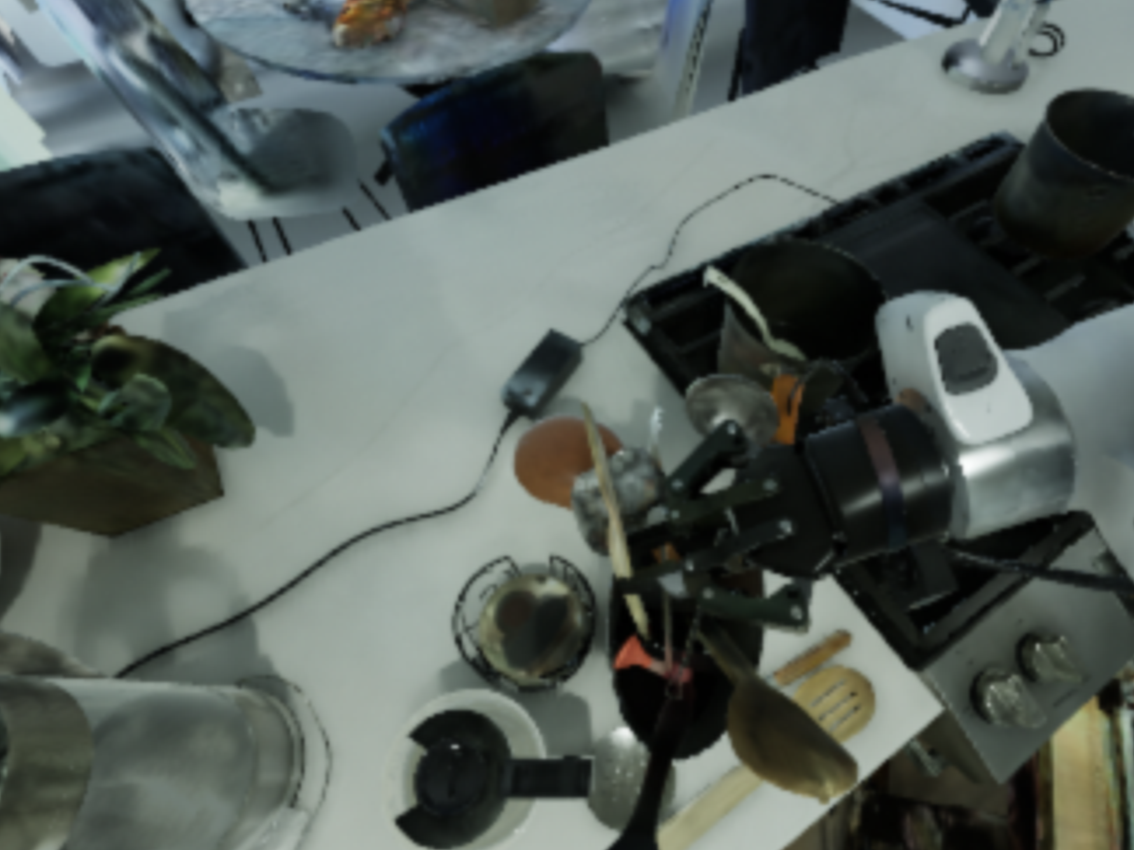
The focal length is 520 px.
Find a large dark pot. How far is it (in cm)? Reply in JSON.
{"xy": [1062, 194], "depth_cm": 67.5}
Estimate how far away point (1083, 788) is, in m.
0.668
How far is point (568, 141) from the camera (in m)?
1.008
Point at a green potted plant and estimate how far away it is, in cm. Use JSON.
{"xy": [92, 421], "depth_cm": 45.1}
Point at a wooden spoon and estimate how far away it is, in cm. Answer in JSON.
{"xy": [768, 739], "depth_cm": 25.4}
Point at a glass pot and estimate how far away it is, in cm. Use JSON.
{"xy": [460, 767], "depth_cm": 39.3}
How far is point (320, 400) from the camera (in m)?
0.628
